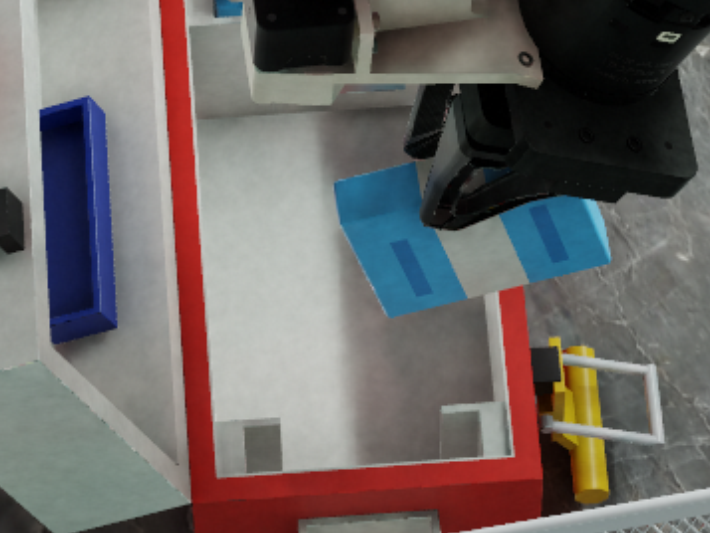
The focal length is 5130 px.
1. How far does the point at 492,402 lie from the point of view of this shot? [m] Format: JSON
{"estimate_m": 1.78}
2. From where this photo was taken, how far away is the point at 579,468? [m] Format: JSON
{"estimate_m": 1.83}
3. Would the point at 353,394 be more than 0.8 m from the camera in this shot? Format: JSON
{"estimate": true}
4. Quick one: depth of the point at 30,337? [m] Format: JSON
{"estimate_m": 1.67}
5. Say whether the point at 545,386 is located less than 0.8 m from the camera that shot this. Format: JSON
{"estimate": false}
